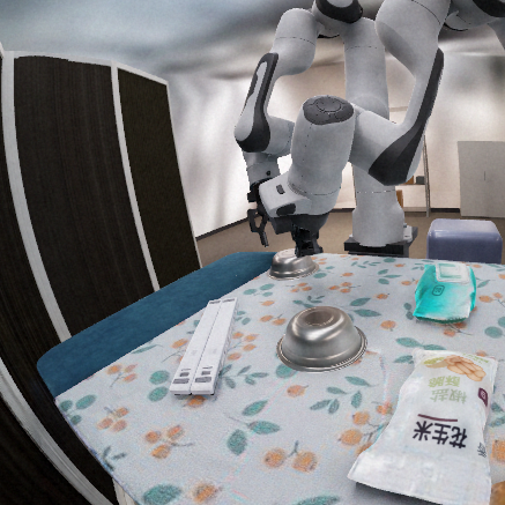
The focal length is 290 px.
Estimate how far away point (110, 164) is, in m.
1.014
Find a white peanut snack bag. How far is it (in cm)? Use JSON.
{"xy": [444, 453], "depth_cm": 18.4}
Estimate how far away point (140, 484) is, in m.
0.213
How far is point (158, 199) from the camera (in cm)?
136.2
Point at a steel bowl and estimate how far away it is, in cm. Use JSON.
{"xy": [282, 260], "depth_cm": 67.8}
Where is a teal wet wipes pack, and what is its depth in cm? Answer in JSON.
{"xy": [437, 302], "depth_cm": 42.3}
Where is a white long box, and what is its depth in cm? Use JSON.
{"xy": [206, 368], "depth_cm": 37.3}
